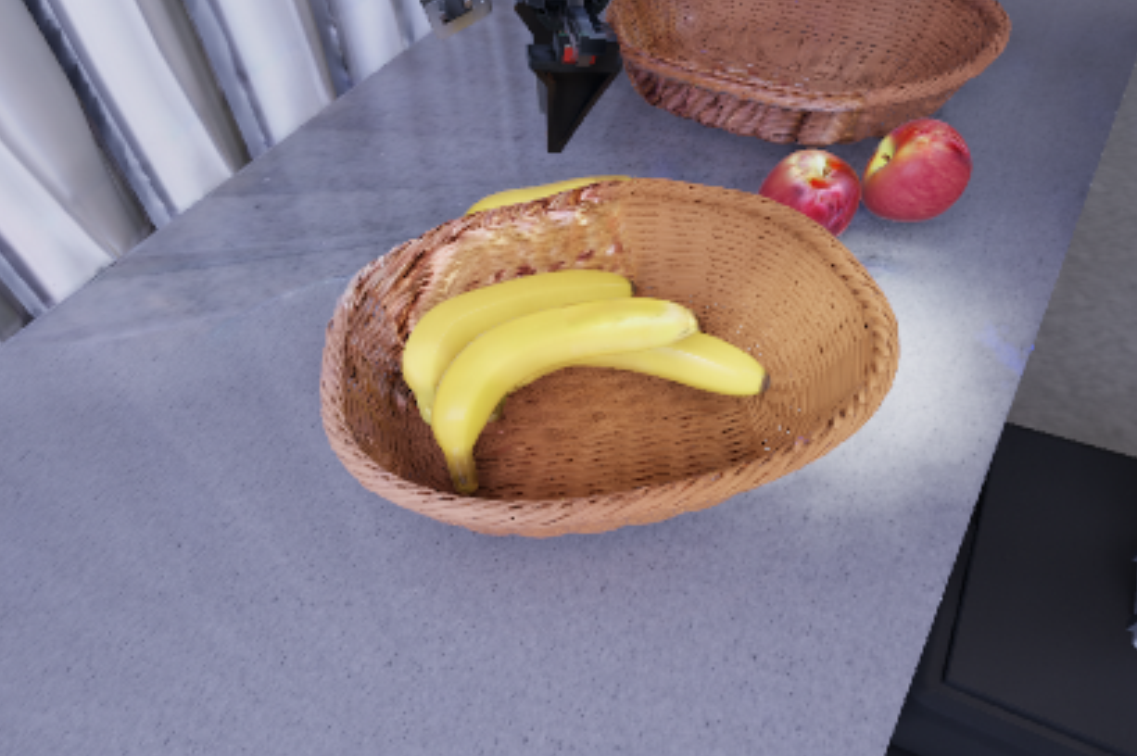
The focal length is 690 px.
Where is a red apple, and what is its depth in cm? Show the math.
Location: (907, 154)
Edges: (917, 119), (917, 222)
Size in pixels = 222 - 119 = 103 px
True size: about 7.6 cm
Distance from the camera = focal length * true size / size in pixels = 690 * 7.6 / 103 = 50.9 cm
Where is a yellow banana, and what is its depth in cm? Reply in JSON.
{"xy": [493, 351], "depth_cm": 45.5}
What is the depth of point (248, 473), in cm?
51.6
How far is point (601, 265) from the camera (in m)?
0.569
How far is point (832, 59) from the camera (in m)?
0.742
